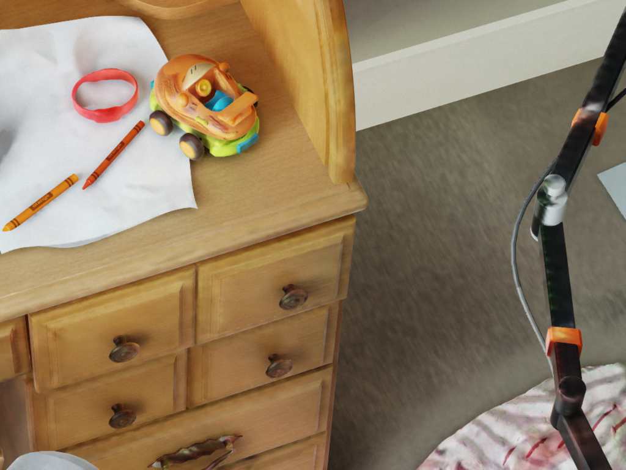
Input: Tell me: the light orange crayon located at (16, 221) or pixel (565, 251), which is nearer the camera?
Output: pixel (565, 251)
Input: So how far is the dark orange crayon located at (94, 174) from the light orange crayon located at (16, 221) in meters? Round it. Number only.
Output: 0.1
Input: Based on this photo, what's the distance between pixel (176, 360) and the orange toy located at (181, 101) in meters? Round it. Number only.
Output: 0.3
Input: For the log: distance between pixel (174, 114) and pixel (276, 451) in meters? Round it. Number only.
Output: 0.6
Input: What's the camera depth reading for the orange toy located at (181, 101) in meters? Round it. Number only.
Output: 2.4
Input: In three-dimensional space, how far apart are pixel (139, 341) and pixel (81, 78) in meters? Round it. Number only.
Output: 0.3
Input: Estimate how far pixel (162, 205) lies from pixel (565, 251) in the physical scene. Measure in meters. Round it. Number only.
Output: 0.6
